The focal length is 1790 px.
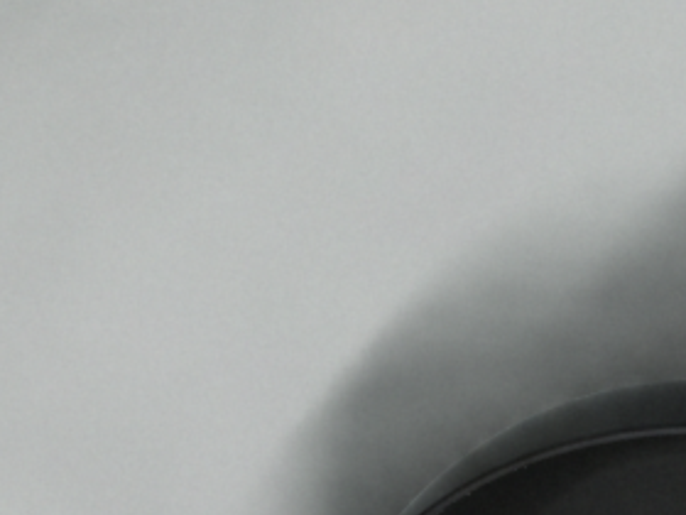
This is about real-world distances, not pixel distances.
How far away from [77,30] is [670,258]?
141 mm

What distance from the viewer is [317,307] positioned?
16.39 inches

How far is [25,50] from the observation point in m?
0.397

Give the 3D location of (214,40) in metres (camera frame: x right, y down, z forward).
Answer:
(-0.028, -0.047, 0.395)

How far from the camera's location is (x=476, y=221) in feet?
1.329

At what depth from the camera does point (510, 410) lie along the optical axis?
42.2cm

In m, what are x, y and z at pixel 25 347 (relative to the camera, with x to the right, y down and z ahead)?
(-0.073, 0.021, 0.419)

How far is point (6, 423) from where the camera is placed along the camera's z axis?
42.5 centimetres

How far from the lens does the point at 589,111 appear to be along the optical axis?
1.284ft

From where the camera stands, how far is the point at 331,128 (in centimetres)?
40.0

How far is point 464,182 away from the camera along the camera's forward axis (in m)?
0.402

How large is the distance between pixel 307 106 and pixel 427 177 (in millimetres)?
31

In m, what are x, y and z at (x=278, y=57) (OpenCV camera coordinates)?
(-0.014, -0.044, 0.395)

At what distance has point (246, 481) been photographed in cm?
43.0
